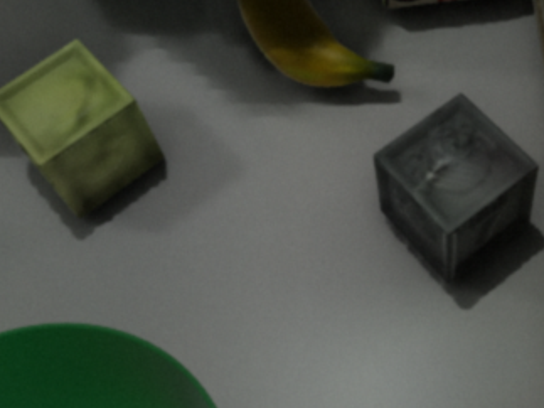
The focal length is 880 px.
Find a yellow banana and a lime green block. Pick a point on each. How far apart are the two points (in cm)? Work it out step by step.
Yellow banana: pixel (297, 44), depth ≈ 46.7 cm
Lime green block: pixel (86, 147), depth ≈ 42.6 cm
Offset across the image ≈ 11.1 cm
Depth offset = 46.7 - 42.6 = 4.1 cm
Total distance = sqrt(offset across the image^2 + depth offset^2) = sqrt(11.1^2 + 4.1^2) = 11.8 cm
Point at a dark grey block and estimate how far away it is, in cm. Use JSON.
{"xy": [442, 179], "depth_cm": 39.5}
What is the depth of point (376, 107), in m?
0.481
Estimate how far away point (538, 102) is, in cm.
47.8
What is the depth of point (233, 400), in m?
0.400
